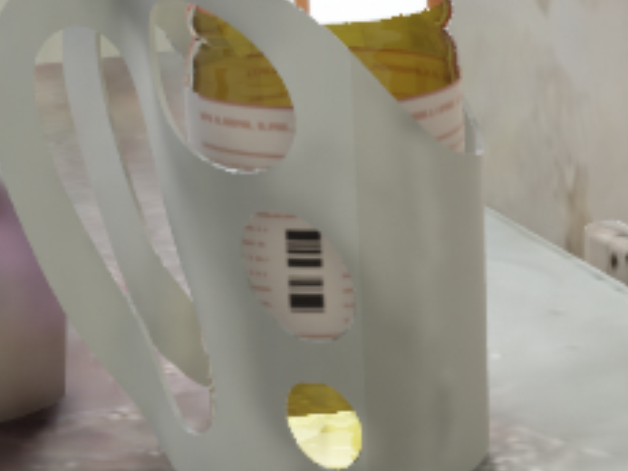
pixel column 44, row 295 depth value ... 560 millimeters
pixel column 387, row 309 depth value ... 481 millimeters
nearest to cam (pixel column 333, row 311|pixel column 507, row 393) ... pixel column 333, row 311
measured depth of pixel column 371, row 121 ... 466 millimeters
pixel column 420, row 181 camera depth ... 475 millimeters
sensor-to-pixel column 281, row 249 distance ... 480 millimeters
